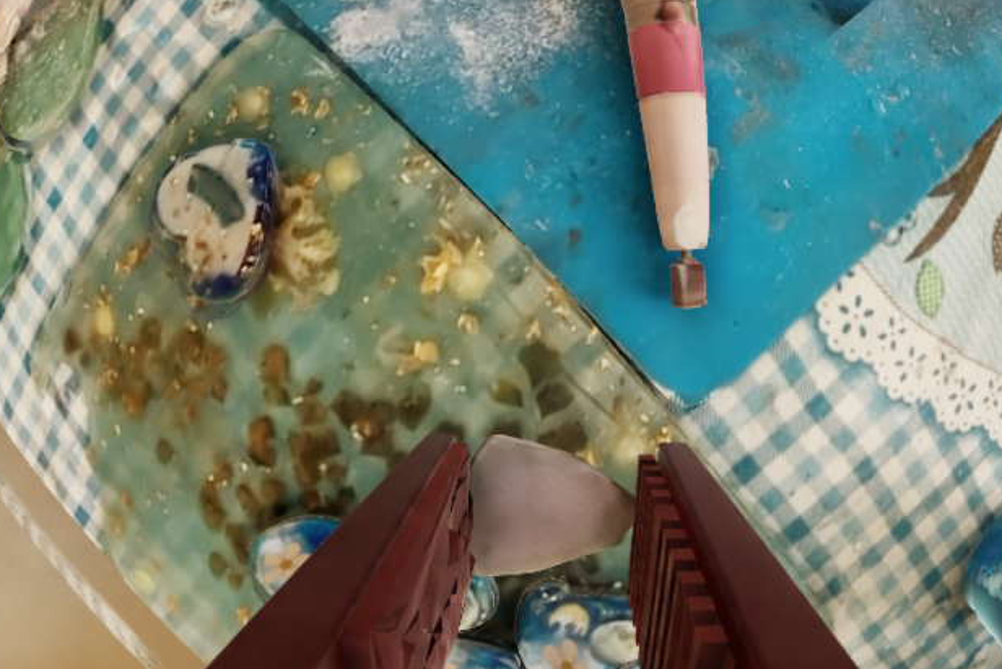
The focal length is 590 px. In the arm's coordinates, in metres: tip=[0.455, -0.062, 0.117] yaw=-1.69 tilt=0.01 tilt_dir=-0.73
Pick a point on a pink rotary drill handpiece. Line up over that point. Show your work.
Pink rotary drill handpiece: at (674, 119)
Spot straight below the gripper: (561, 379)
Gap right in the image ≈ 0.028 m
Gap up in the image ≈ 0.073 m
Image right, in the arm's axes = (cos(yaw), sin(yaw)) = (cos(-1.69), sin(-1.69)) = (-0.119, -0.993)
Image up, in the arm's axes = (-sin(yaw), cos(yaw)) = (0.993, -0.119)
Move = gap right × image right + gap up × image up = 0.028 × (-0.119, -0.993) + 0.073 × (0.993, -0.119) = (0.069, -0.036) m
Goal = tip + move = (0.455, -0.062) + (0.069, -0.036) = (0.524, -0.098) m
Distance to move = √(0.069² + (-0.036)²) = 0.078 m
Already lined up (within 0.02 m)? 0.078 ≥ 0.02, so no
